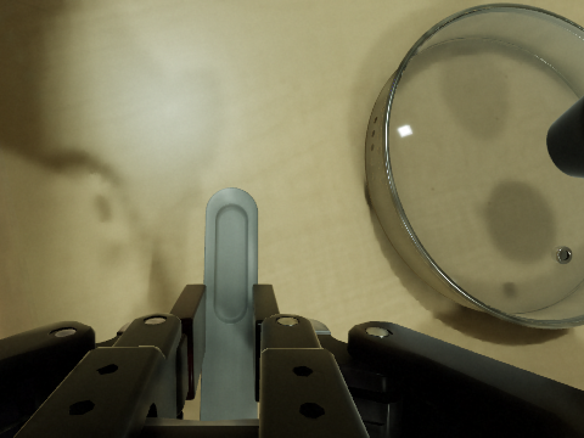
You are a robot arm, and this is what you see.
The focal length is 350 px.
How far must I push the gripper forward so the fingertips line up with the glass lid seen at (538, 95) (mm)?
84
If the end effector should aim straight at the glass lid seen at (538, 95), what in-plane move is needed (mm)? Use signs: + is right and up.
(172, 97)
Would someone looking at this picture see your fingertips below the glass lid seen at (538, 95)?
yes
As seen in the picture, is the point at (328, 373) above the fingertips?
no
